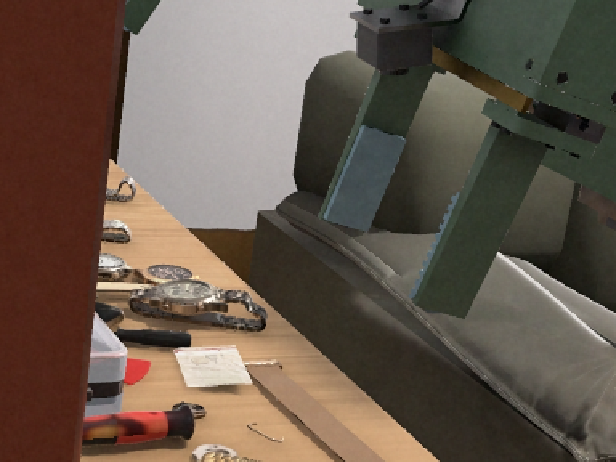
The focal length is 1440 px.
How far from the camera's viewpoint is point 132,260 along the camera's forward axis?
1083 mm

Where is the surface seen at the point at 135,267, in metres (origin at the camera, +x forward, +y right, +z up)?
(1.070, -0.129, -0.027)

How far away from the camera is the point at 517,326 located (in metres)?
1.812

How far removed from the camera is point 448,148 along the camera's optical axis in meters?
2.017

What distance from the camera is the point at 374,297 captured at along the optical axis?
80.94 inches

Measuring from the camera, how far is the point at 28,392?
10.07 inches

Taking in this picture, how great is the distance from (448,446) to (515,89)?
1386 mm

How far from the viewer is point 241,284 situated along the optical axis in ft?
3.493

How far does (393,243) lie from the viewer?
203.5cm

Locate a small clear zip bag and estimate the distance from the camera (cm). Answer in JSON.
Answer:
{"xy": [204, 368], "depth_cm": 88.5}

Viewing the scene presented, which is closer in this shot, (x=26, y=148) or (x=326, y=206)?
(x=26, y=148)

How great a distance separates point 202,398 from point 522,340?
98.6 centimetres

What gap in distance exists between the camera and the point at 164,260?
1.094 metres

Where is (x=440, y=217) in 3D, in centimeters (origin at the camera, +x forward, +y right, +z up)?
(204.6, 18.7, 1.9)

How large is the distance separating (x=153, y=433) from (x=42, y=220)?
0.543m

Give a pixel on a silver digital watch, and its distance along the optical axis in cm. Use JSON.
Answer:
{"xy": [193, 302], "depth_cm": 95.7}

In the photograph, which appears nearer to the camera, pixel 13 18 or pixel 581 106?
pixel 13 18

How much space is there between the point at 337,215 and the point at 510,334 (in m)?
1.189

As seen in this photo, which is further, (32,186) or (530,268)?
(530,268)
